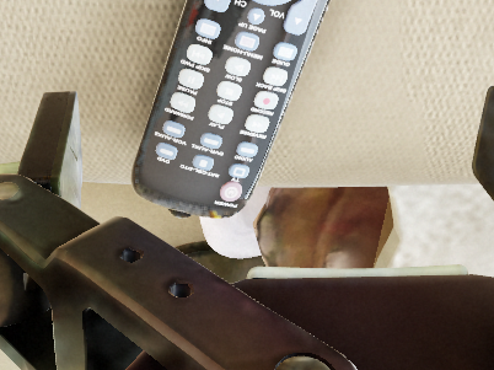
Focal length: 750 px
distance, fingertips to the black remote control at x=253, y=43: 86 millimetres
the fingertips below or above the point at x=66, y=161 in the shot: above
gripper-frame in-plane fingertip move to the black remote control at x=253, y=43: 8 millimetres right, then 18 millimetres down
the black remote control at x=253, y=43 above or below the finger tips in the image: above
